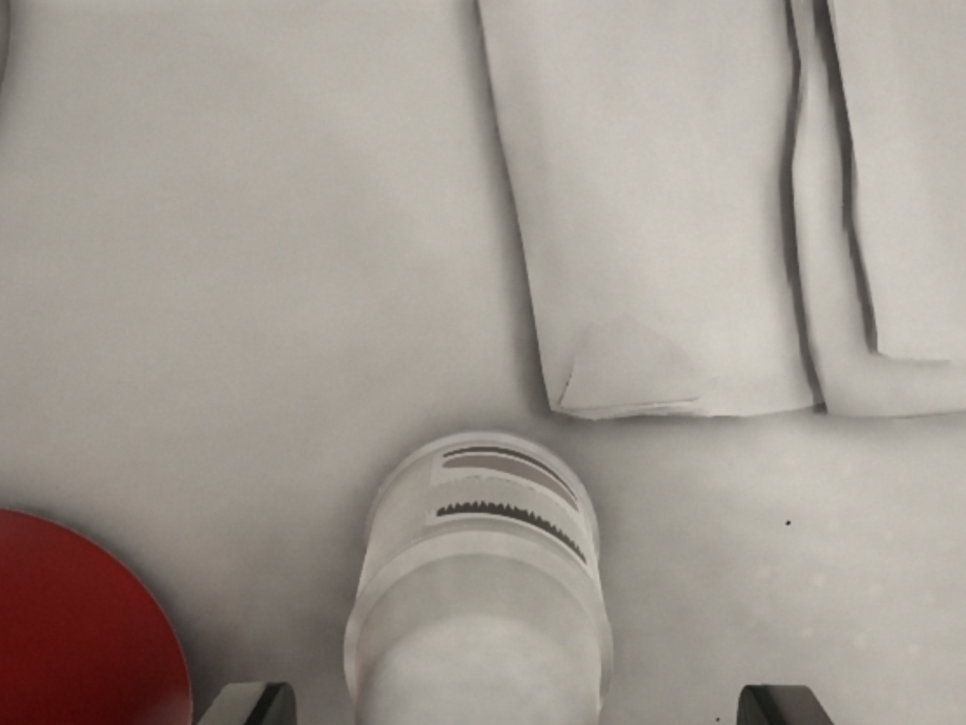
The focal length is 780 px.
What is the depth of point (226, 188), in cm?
14.4
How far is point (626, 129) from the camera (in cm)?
13.2
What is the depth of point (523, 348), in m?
0.150
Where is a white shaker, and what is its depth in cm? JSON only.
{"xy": [452, 631], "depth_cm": 8.7}
